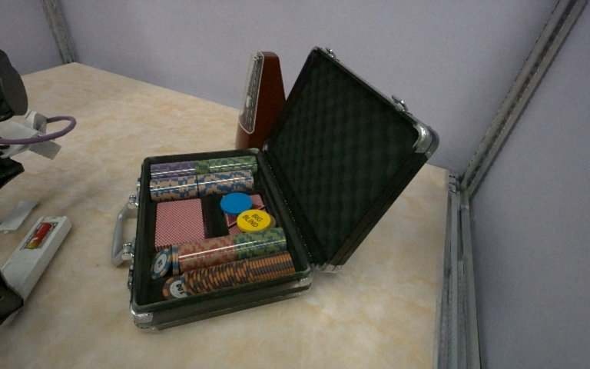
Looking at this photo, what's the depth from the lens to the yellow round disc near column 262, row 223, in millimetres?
453
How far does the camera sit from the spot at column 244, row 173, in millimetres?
524
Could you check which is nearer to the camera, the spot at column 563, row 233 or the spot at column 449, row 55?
spot at column 563, row 233
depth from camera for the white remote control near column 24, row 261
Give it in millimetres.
374
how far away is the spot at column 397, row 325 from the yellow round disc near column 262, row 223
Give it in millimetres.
221
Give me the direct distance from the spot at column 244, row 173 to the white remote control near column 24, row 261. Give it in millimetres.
304
